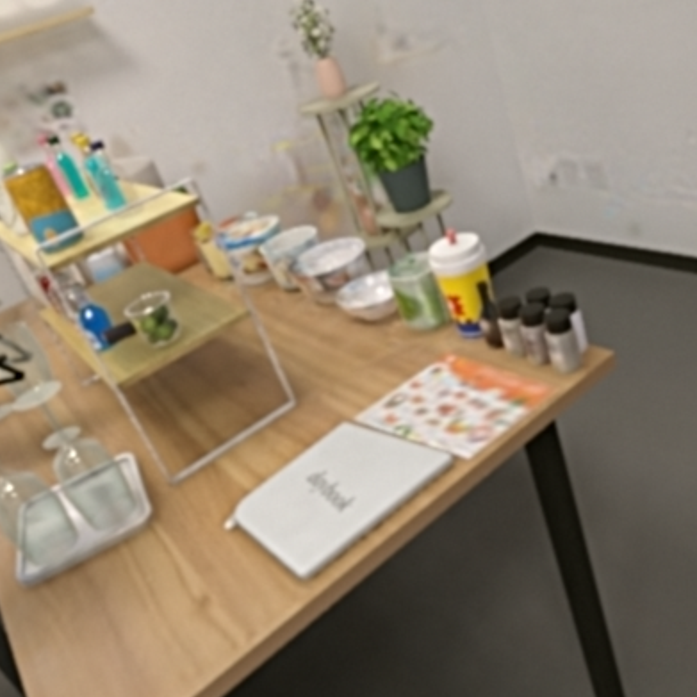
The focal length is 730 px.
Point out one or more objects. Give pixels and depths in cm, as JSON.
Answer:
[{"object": "spice jar", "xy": [564, 350], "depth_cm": 93.7}, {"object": "light grey daybook", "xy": [341, 510], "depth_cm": 86.2}, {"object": "orange white sheet", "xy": [455, 409], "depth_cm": 97.6}, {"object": "shelf rack", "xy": [211, 318], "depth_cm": 108.7}, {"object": "printed can", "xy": [34, 200], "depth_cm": 92.8}, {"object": "glass", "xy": [77, 457], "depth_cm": 96.9}]

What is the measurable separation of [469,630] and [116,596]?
942mm

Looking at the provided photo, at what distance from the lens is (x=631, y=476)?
180.5 centimetres

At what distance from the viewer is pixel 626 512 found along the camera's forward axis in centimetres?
171.4

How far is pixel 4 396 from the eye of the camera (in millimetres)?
1566

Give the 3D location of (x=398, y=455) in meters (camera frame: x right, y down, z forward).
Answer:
(0.064, 0.133, 0.913)

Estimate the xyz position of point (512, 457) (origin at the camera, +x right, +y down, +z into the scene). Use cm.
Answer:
(46.6, 30.7, 203.2)

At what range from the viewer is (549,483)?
1070mm

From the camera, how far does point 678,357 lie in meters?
2.15

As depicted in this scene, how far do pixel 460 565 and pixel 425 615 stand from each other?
0.15 metres

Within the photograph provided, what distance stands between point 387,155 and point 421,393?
134.6 centimetres

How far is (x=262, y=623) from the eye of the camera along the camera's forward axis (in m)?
0.78

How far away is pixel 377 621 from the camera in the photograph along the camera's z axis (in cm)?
171.7

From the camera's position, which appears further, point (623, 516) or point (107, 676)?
point (623, 516)

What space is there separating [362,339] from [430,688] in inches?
30.63

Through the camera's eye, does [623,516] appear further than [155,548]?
Yes

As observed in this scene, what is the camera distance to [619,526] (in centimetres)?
168.6

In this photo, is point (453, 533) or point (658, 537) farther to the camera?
point (453, 533)
